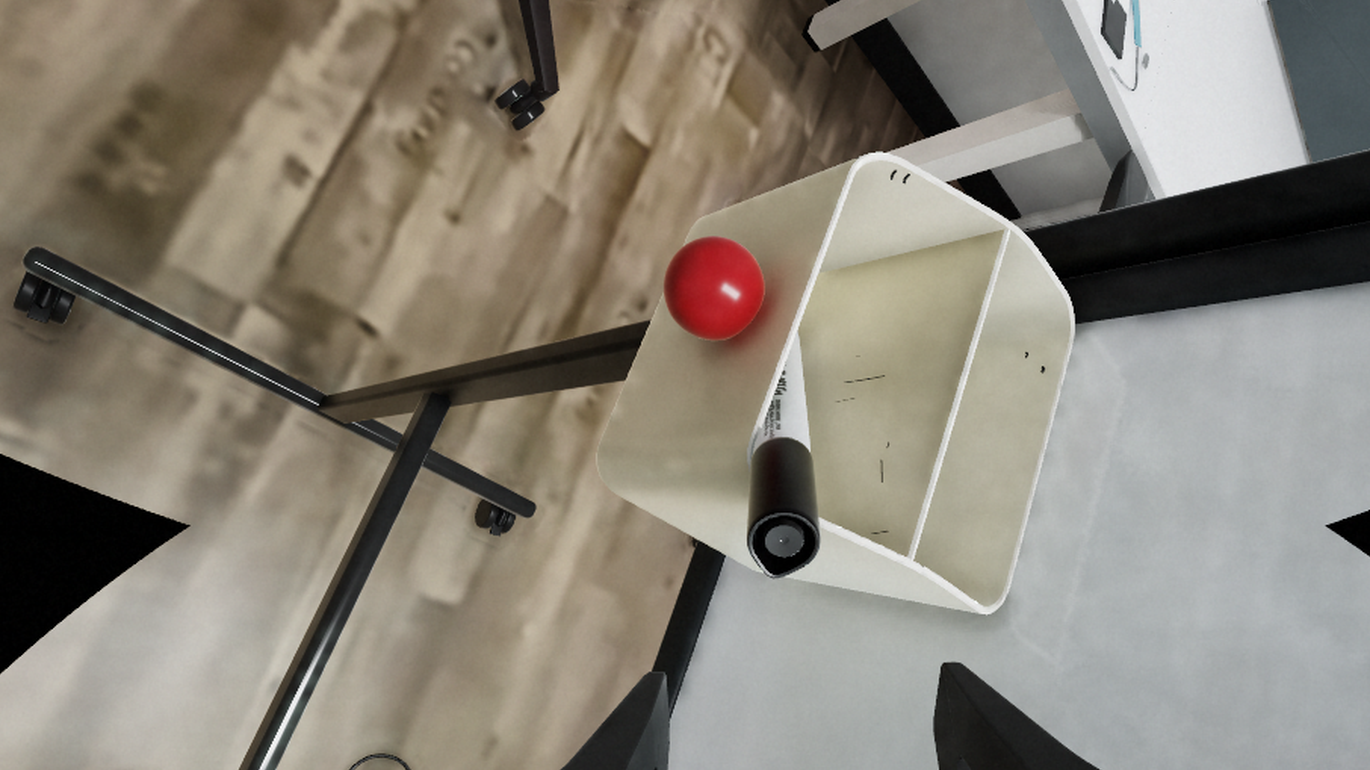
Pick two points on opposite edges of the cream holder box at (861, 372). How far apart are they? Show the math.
Actual size ≈ 14.4 cm
Opposite edges: (651, 318), (1052, 421)
Apparent size = √((1052 - 651)² + (421 - 318)²) = 414 px
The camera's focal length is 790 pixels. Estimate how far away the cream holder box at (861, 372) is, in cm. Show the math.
Depth = focal length × actual size / apparent size = 790 × 14.4 / 414 = 27.5 cm
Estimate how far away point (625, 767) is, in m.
0.093
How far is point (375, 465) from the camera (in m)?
1.055
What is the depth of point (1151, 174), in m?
1.026
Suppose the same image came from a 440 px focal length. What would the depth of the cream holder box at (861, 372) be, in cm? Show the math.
Depth = focal length × actual size / apparent size = 440 × 14.4 / 414 = 15.3 cm
